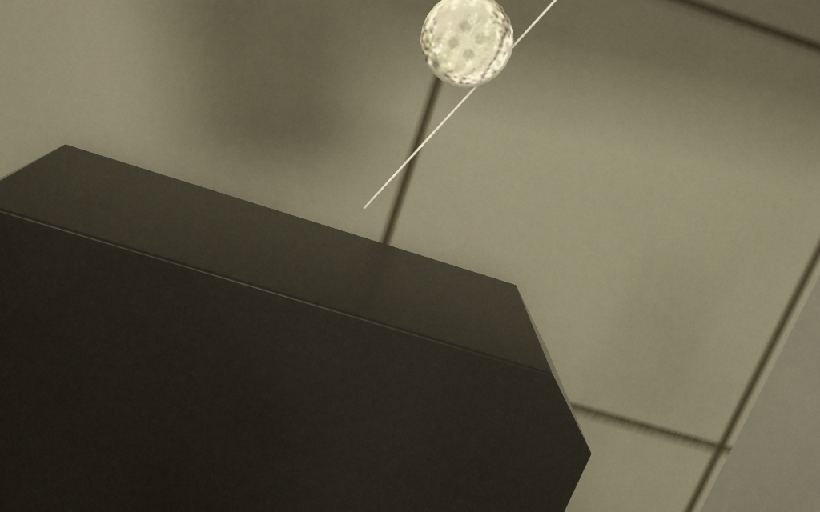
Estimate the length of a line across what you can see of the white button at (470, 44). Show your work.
Actual span ≈ 1.1 cm
Edge pixels: (420, 44), (513, 44)
Span in pixels = 513 - 420 = 93 px
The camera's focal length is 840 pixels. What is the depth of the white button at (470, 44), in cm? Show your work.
Depth = focal length × actual span / span in pixels = 840 × 1.1 / 93 = 9.9 cm
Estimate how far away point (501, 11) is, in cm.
10.1
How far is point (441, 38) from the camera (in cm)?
10.2
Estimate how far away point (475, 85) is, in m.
0.104
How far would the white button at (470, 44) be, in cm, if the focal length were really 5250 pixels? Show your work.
Depth = focal length × actual span / span in pixels = 5250 × 1.1 / 93 = 62.1 cm
